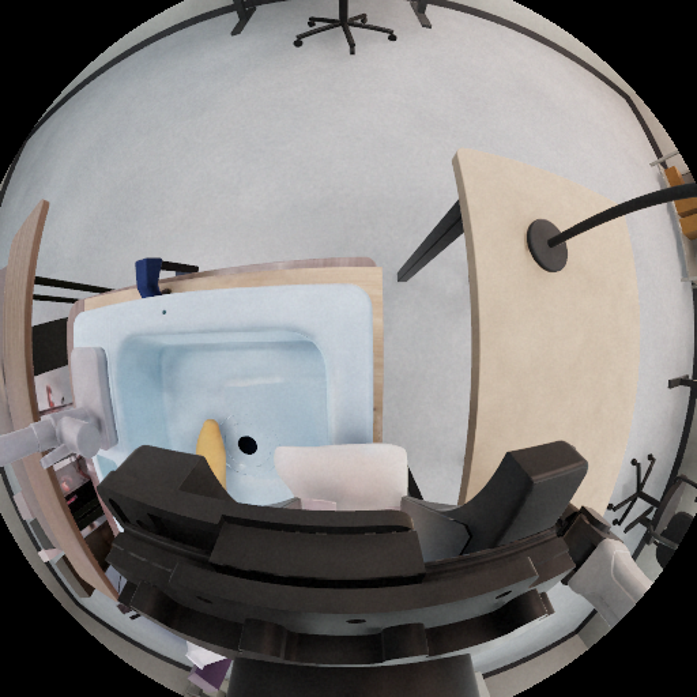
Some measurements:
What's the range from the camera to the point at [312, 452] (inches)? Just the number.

5

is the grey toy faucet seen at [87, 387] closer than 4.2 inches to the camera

no

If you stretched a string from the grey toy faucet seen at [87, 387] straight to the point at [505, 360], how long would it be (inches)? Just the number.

16

